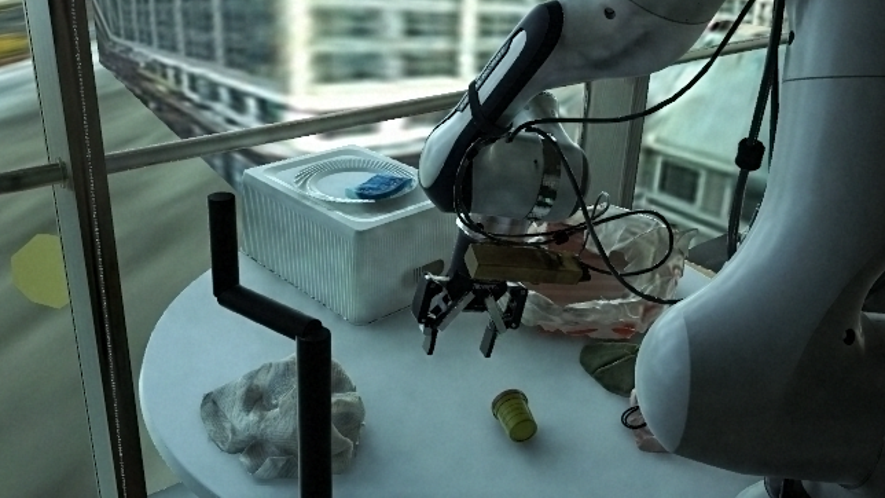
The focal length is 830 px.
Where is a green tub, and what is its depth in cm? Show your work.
Position in the image: (514, 407)
Edges: (505, 396), (527, 441)
Apparent size = sqrt((527 - 505)^2 + (441 - 396)^2) = 50 px
Physical size: about 6.3 cm
Distance from the camera = focal length * physical size / apparent size = 830 * 6.3 / 50 = 104.6 cm
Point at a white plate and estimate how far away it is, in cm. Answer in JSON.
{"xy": [352, 171], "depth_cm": 155.5}
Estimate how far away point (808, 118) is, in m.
0.49
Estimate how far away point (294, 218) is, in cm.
142.1
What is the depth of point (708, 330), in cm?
49.6
